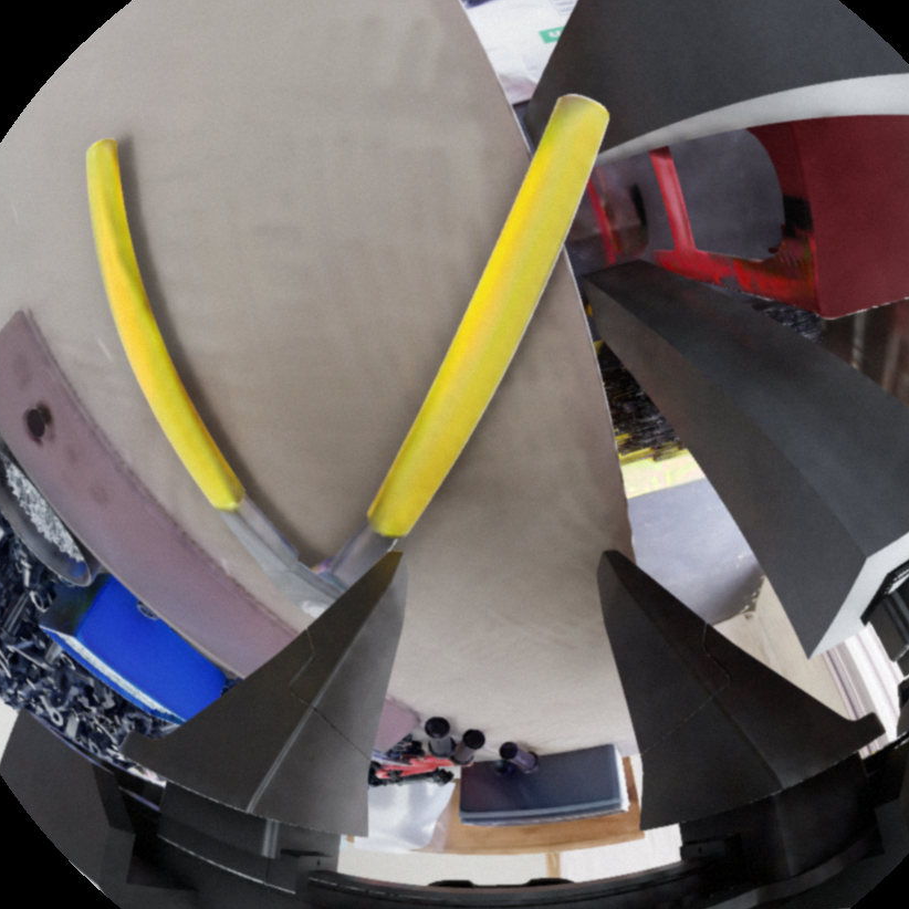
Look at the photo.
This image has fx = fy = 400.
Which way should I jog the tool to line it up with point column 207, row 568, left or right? Left!
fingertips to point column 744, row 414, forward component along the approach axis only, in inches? I'd say 6.8 inches.
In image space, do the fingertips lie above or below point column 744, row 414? In the frame, the fingertips are below point column 744, row 414.
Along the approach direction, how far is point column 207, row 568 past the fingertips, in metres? 0.009 metres in the pointing direction.
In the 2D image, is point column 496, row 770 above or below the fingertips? In the 2D image, point column 496, row 770 is below the fingertips.
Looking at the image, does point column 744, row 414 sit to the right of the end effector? Yes.
